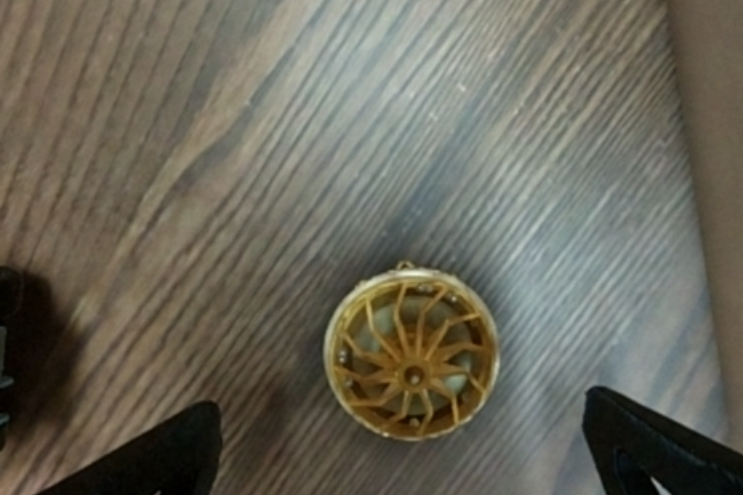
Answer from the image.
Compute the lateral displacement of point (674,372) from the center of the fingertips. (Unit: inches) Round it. right by 4 inches
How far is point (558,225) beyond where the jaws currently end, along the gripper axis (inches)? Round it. 2 inches
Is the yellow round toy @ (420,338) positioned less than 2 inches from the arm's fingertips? yes
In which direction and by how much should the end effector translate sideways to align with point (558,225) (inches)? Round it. right by 2 inches
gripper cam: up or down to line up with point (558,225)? up
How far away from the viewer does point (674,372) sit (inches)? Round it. 5 inches
